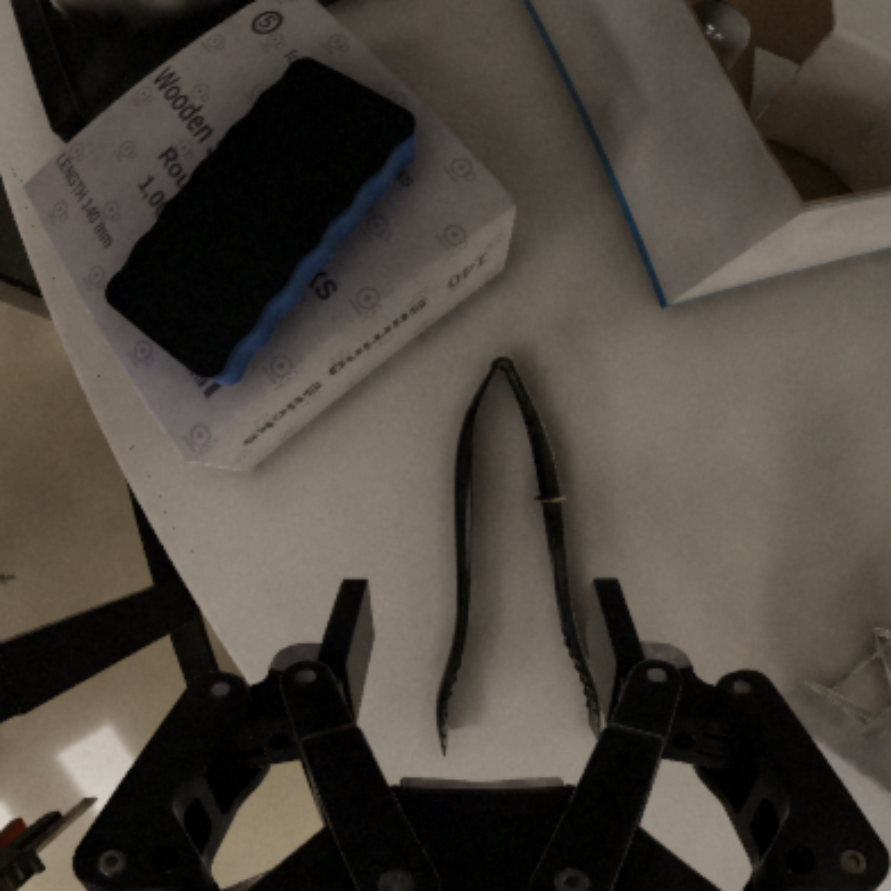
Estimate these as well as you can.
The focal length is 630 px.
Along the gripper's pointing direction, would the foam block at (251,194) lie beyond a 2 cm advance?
Yes.
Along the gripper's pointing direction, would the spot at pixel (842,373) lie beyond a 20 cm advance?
No.
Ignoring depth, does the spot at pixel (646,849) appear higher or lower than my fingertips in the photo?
Lower.
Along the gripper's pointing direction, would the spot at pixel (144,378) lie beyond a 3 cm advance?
Yes.
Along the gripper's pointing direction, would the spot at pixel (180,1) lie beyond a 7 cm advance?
Yes.
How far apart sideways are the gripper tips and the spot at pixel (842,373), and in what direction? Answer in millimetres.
179 mm to the right.
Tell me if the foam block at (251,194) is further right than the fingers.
No.
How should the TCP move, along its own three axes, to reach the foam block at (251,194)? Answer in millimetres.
71 mm to the left; 112 mm up; 45 mm forward.
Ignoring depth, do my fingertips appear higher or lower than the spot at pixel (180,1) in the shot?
Lower.
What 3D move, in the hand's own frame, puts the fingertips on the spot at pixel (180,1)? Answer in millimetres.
143 mm to the left; 222 mm up; 145 mm forward.
